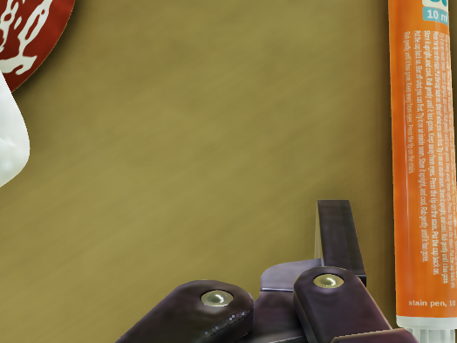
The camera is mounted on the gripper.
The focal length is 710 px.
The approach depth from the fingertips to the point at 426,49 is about three centimetres.
